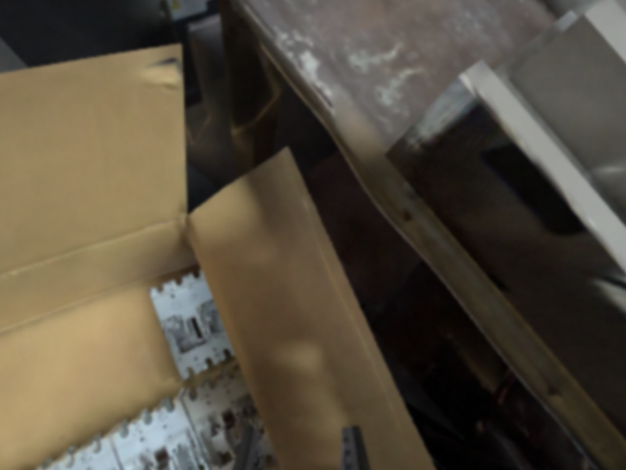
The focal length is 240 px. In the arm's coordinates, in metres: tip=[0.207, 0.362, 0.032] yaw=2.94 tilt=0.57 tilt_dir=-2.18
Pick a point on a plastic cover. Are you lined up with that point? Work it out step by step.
Plastic cover: pixel (96, 469)
Spot straight below the gripper: (275, 374)
Error right in the image ≈ -0.176 m
Error up in the image ≈ -0.127 m
Image right, in the arm's axes = (cos(yaw), sin(yaw)) = (cos(2.94), sin(2.94)) = (-0.980, 0.200)
Image up, in the arm's axes = (-sin(yaw), cos(yaw)) = (-0.200, -0.980)
Move = error right × image right + error up × image up = -0.176 × (-0.980, 0.200) + (-0.127) × (-0.200, -0.980) = (0.198, 0.089) m
Target = tip + move = (0.207, 0.362) + (0.198, 0.089) = (0.405, 0.451) m
Distance to move = √(0.198² + 0.089²) = 0.217 m
Lined up (within 0.02 m)? 0.217 ≥ 0.02, so no
